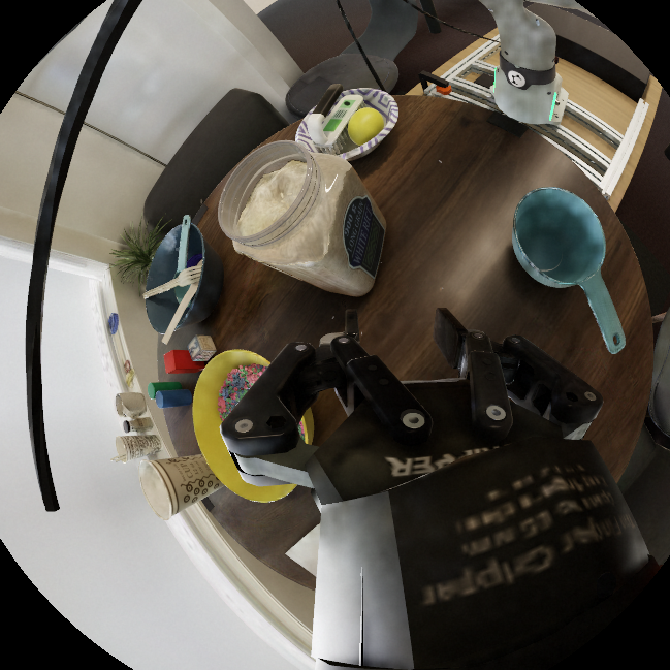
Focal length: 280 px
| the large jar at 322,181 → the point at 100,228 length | 183 cm |
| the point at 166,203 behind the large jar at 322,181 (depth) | 101 cm |
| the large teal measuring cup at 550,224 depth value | 21 cm |
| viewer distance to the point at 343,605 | 3 cm |
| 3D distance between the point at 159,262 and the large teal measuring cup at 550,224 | 57 cm |
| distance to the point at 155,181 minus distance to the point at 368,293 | 95 cm |
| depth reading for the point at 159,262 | 41 cm |
